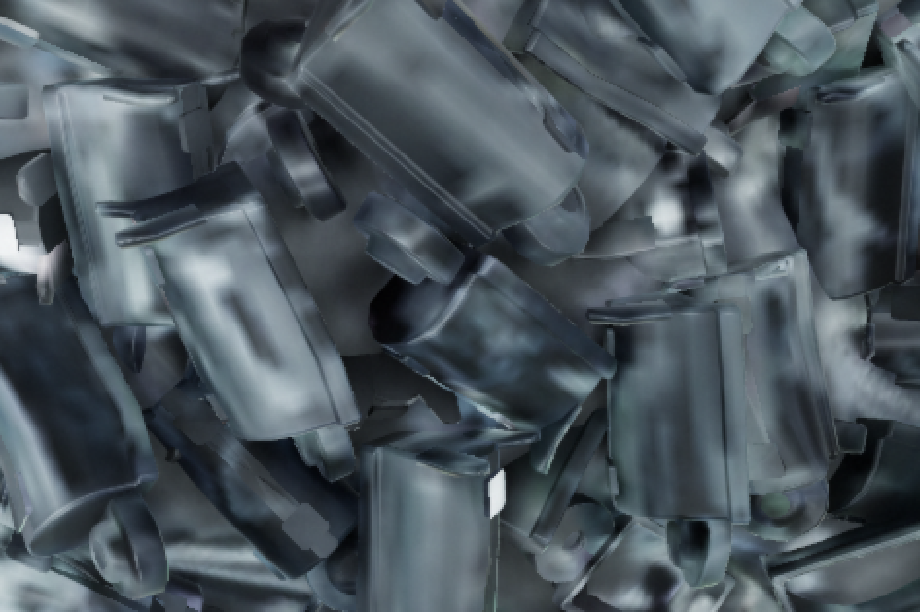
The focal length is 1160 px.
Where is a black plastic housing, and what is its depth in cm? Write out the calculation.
Pixel: (510, 170)
Edge pixels: (396, 181), (509, 52)
Span in pixels = √((509 − 396)² + (181 − 52)²) = 171 px
True span ≈ 1.6 cm
Depth = focal length × true span / span in pixels = 1160 × 1.6 / 171 = 10.9 cm
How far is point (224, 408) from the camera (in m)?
0.123
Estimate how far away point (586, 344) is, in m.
0.128
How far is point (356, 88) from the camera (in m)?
0.105
